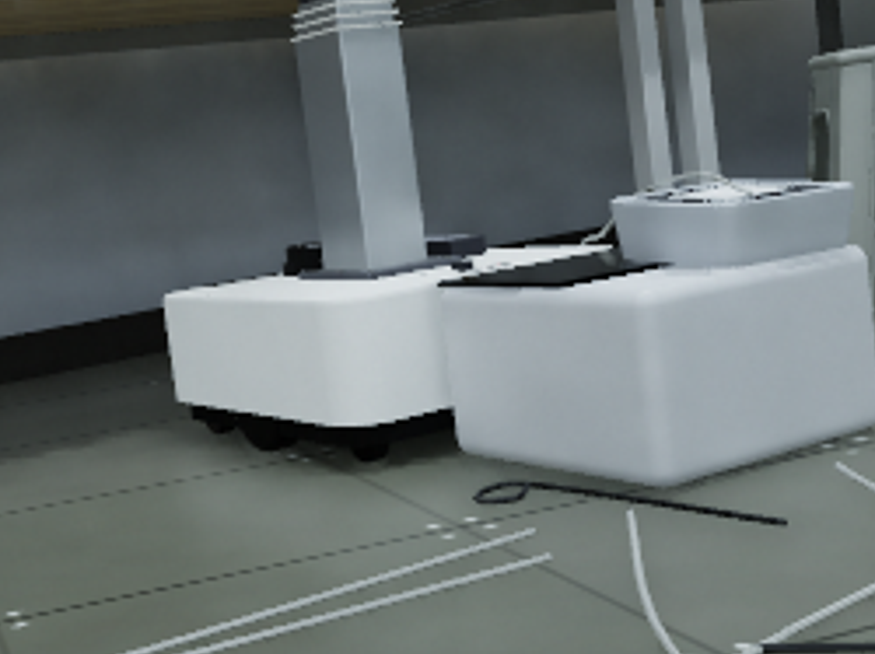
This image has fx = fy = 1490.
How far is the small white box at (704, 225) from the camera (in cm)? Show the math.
Real size ≈ 26.1 cm
Edge pixels: (616, 225), (850, 225)
Size in the image = 850 - 616 = 234 px
Depth = focal length * real size / size in the image = 1490 * 26.1 / 234 = 166.2 cm
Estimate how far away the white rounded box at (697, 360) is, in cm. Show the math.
Real size ≈ 49.0 cm
Edge pixels: (451, 386), (874, 343)
Size in the image = sqrt((874 - 451)^2 + (386 - 343)^2) = 425 px
Depth = focal length * real size / size in the image = 1490 * 49.0 / 425 = 171.8 cm
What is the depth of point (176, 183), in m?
3.44
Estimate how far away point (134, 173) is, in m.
3.38
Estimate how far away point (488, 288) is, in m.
1.79
